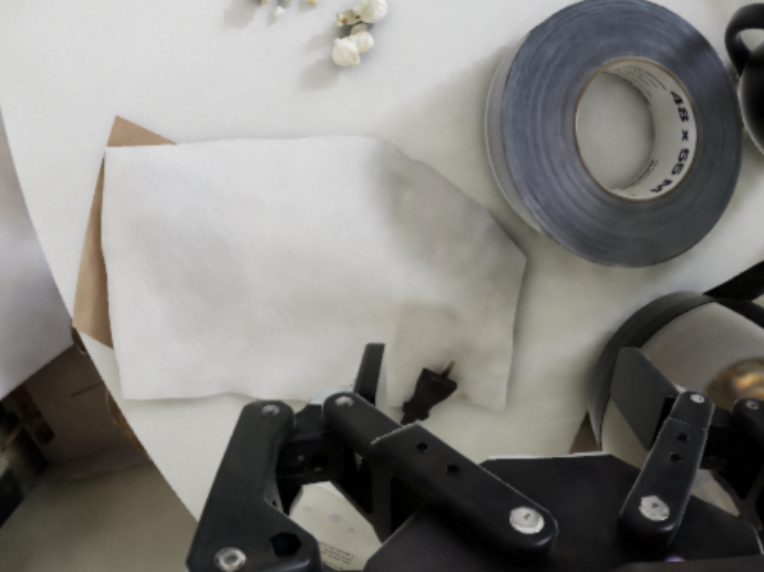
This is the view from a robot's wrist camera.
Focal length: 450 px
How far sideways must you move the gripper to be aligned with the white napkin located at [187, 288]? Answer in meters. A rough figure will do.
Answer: left by 0.18 metres
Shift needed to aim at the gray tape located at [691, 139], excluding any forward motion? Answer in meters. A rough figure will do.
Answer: right by 0.12 metres and up by 0.09 metres
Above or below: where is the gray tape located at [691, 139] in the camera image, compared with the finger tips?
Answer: above
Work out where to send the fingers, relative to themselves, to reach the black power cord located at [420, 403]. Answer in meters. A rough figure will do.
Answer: left by 0.03 metres, down by 0.08 metres and forward by 0.10 metres
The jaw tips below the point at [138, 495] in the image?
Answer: no
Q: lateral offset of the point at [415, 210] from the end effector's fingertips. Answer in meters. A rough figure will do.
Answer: left by 0.03 metres
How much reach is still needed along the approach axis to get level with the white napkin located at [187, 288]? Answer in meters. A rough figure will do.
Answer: 0.10 metres
